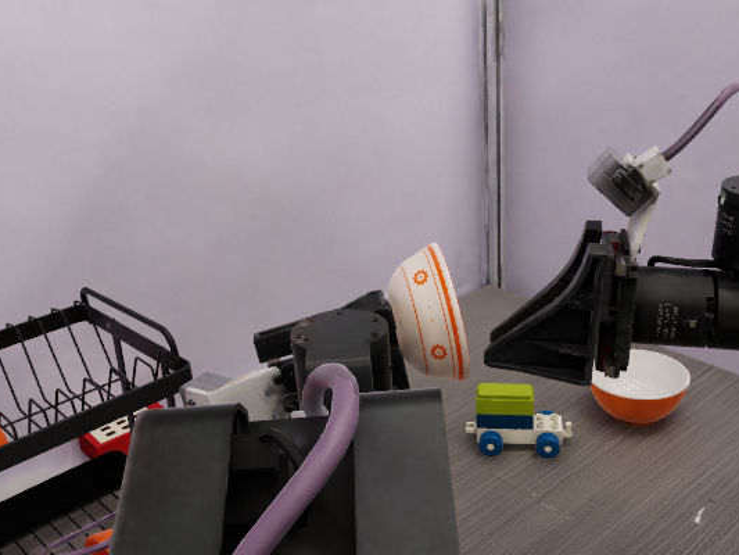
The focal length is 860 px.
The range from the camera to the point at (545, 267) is 53.7 inches.
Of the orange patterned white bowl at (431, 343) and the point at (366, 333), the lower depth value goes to the point at (366, 333).
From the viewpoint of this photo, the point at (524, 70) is 50.3 inches away.
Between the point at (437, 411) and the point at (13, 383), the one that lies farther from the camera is the point at (13, 383).
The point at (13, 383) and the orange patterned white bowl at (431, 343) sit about 21.9 inches from each other.
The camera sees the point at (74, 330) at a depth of 39.5 inches.
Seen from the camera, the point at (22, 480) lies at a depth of 39.8 inches.
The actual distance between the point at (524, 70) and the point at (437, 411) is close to 43.7 inches.
